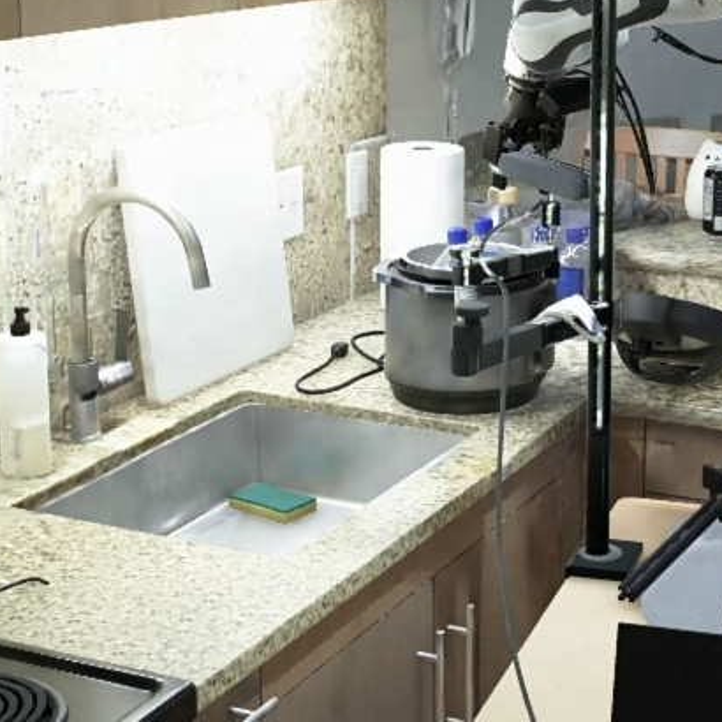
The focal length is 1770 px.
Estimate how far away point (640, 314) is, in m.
2.61
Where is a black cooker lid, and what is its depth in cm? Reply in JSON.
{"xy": [699, 342], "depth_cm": 263.9}
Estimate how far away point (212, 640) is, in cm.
178.0
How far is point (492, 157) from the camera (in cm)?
249.8
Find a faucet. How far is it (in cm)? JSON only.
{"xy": [87, 375], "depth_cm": 236.2}
